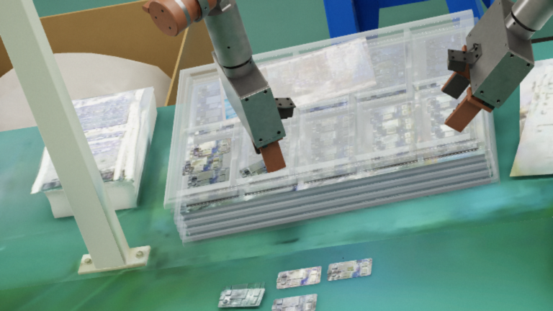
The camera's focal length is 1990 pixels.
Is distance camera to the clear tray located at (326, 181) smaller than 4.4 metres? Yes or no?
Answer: yes
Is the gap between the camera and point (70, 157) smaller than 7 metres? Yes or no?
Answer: yes
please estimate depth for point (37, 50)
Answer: I'd say 2.60 metres.
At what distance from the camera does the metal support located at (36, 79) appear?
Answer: Its depth is about 2.63 metres.
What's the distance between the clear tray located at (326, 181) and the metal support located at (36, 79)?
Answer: 0.42 metres or so.
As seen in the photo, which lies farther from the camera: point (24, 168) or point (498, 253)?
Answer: Point (24, 168) is further.
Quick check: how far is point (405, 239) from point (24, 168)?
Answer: ~0.69 metres
